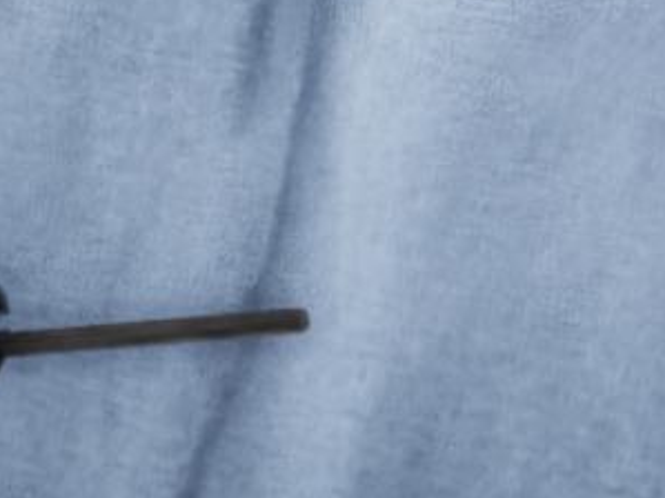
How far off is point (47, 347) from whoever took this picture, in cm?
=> The depth is 17.9 cm.
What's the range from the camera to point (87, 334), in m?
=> Roughly 0.180 m from the viewpoint.
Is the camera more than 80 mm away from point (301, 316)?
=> Yep.
